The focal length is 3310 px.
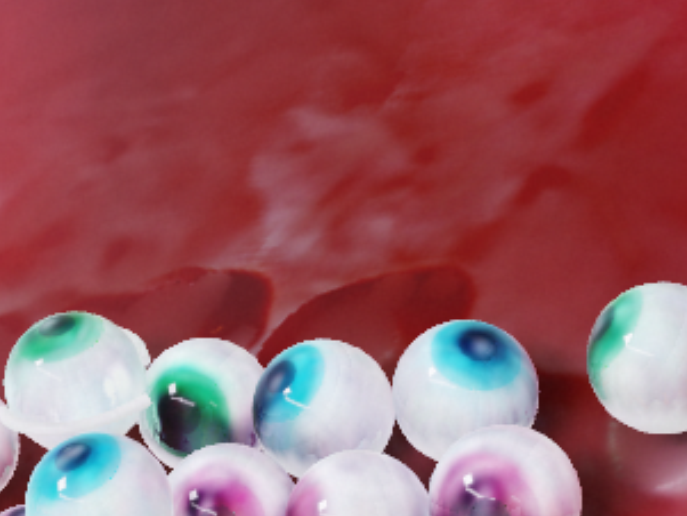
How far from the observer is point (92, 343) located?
425 millimetres

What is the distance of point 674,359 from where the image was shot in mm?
397

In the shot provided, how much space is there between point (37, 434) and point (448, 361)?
0.180 feet

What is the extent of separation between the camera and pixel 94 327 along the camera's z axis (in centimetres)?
42.7

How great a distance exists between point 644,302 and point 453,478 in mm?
32

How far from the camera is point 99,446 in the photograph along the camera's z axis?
408mm

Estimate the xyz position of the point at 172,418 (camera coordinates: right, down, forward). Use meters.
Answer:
(-0.022, 0.021, 0.432)

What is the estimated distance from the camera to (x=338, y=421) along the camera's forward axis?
0.42 m

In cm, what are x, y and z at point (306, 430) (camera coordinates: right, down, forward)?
(-0.5, 2.2, 42.0)

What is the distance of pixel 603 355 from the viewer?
401 millimetres

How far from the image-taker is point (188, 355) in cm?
43.5

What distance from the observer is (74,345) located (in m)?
0.42

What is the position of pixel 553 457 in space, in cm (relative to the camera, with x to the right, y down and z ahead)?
(2.5, 2.4, 39.6)

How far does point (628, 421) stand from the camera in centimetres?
40.3
